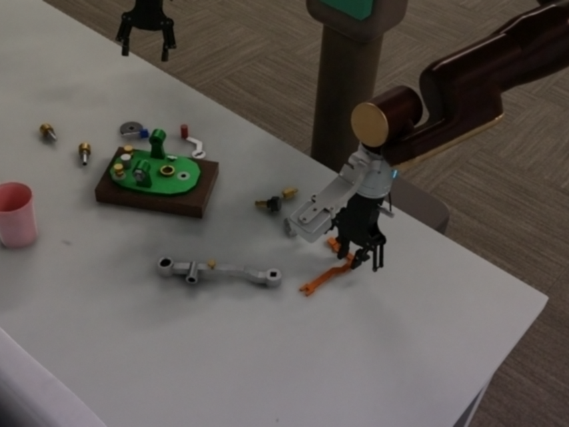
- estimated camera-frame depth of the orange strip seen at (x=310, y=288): 101 centimetres
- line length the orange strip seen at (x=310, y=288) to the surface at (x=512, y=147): 182 centimetres
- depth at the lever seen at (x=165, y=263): 102 centimetres
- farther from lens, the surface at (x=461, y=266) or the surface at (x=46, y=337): The surface at (x=461, y=266)
